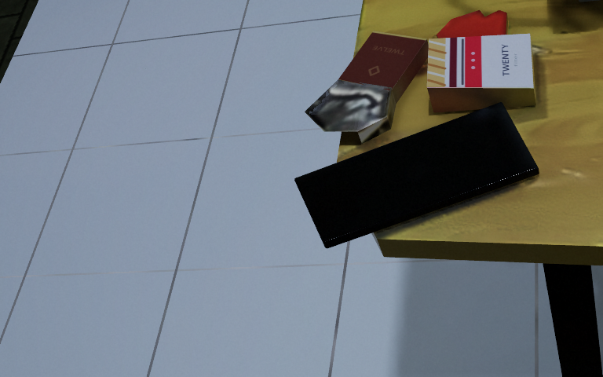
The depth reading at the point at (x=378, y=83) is 836 millimetres.
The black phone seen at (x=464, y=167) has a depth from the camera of 763 millimetres.
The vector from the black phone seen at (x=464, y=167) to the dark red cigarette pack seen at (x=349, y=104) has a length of 123 millimetres.
